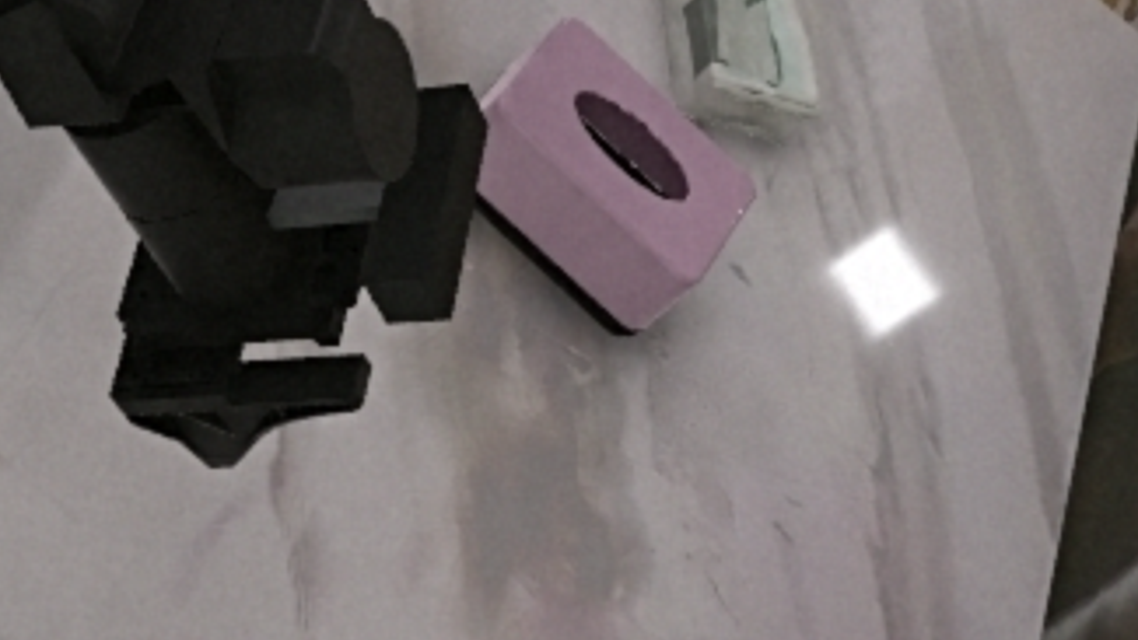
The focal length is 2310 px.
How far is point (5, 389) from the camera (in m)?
1.169
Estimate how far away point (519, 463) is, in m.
1.307
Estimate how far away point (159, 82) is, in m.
0.781
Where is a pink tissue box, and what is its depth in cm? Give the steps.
Position in the image: (544, 141)
Opposite edges: (499, 77), (706, 270)
Size in pixels = sqrt((706 - 499)^2 + (270 - 77)^2) = 283 px
True size ≈ 16.6 cm
Distance from the camera = focal length * true size / size in pixels = 2310 * 16.6 / 283 = 135.5 cm
